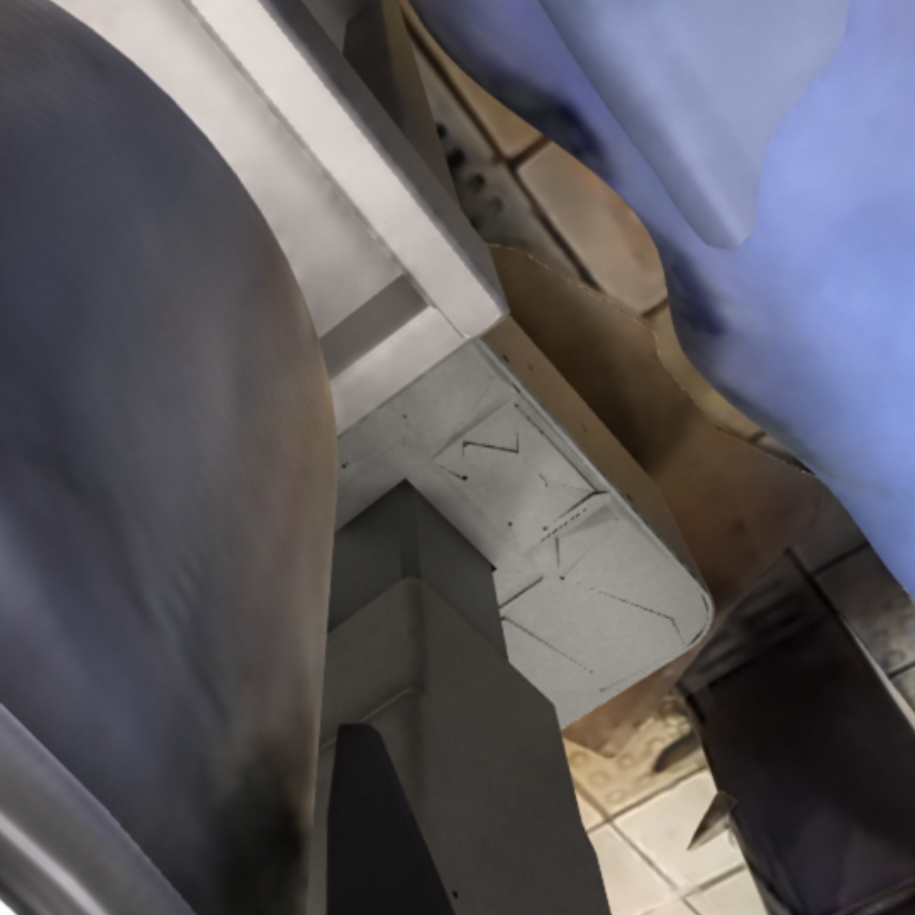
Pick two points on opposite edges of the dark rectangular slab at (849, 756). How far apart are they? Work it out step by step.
Physical size ≈ 23.9 cm
Edge pixels: (735, 839), (913, 712)
Size in the image = sqrt((913 - 735)^2 + (839 - 712)^2) = 219 px
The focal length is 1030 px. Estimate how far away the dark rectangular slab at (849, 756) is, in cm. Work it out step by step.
Distance = focal length * physical size / size in the image = 1030 * 23.9 / 219 = 112.4 cm
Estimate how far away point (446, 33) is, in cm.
20.8
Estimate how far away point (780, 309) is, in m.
0.211
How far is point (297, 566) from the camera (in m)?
0.098
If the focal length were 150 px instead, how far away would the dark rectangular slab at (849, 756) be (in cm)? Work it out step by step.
Distance = focal length * physical size / size in the image = 150 * 23.9 / 219 = 16.4 cm
